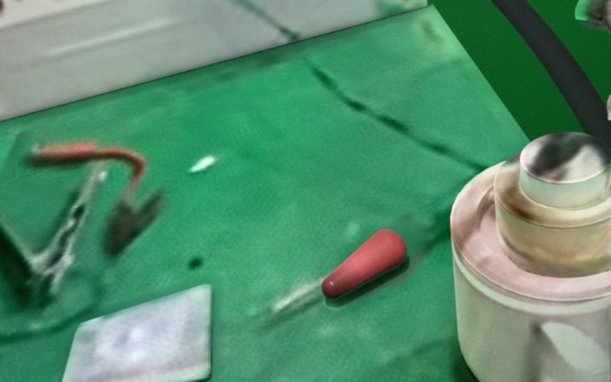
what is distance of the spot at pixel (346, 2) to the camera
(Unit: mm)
575 millimeters.
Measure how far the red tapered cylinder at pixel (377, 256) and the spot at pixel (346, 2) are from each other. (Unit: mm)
153 millimeters.
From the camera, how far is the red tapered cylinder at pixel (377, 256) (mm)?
462 millimeters.
